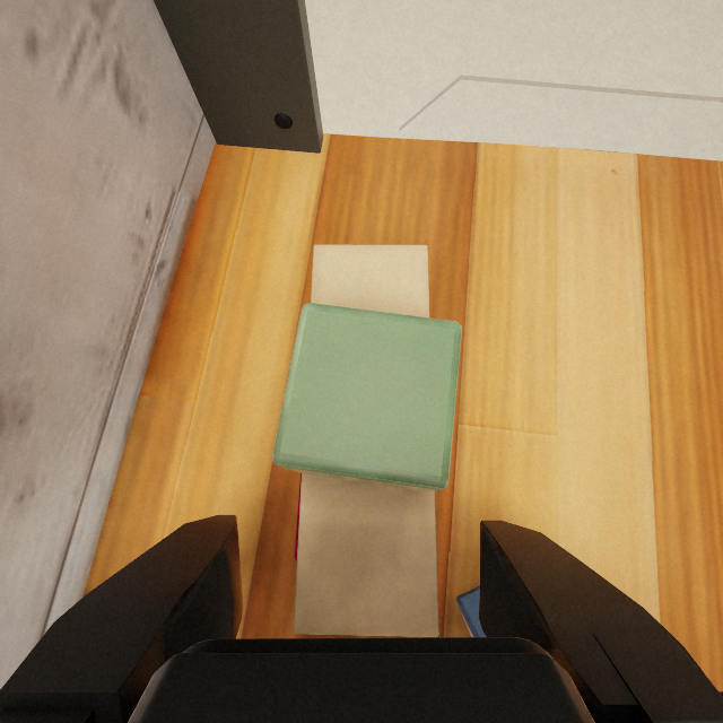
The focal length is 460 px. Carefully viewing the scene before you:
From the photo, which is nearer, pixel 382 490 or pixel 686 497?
pixel 382 490

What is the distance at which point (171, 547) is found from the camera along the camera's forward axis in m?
0.083

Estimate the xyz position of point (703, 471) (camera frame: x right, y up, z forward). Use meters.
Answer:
(0.106, -0.034, 0.142)

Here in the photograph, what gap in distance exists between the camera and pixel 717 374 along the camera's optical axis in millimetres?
150

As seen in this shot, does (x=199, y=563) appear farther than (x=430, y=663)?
Yes

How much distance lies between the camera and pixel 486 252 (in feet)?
0.542

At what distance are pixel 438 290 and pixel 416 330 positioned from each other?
0.284 ft

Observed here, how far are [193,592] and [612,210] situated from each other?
17.9 cm

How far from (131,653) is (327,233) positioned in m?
0.141

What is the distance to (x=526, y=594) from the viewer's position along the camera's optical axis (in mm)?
72

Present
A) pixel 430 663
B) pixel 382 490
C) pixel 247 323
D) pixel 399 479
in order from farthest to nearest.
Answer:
pixel 247 323 → pixel 382 490 → pixel 399 479 → pixel 430 663

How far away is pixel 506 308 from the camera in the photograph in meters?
0.159

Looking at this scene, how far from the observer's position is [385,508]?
0.320 ft

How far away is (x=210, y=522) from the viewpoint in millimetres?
93

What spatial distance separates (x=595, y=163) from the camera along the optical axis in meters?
0.175

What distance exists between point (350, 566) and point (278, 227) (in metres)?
0.123

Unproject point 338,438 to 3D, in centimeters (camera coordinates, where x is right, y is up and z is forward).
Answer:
(-0.4, -1.3, 7.4)

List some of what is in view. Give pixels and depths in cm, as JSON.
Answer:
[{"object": "green block", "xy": [374, 419], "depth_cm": 7.4}]
